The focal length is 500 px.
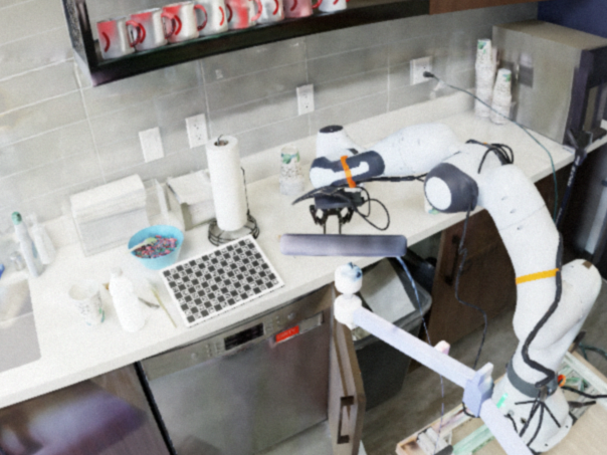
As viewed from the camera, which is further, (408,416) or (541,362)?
(408,416)

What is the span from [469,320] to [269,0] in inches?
63.20

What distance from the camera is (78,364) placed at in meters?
1.164

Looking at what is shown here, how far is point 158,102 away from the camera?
1.539 m

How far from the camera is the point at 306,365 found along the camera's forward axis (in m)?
1.624

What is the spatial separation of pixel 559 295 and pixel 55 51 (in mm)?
1416

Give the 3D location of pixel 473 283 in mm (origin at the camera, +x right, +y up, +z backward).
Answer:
(707, -233, -1997)

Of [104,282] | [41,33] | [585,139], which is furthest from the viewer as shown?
[585,139]

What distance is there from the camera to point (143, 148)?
1.583 meters

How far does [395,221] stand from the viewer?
1.636 meters

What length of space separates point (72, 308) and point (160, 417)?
0.444 meters

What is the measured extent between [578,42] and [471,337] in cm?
143.0

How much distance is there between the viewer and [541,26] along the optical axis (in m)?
2.108

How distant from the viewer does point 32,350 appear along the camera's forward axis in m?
1.401

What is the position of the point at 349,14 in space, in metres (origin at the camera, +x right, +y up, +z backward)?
(0.147, 0.614, -1.372)

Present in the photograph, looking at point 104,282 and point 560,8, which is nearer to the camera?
point 104,282

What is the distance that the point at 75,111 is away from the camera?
55.20 inches
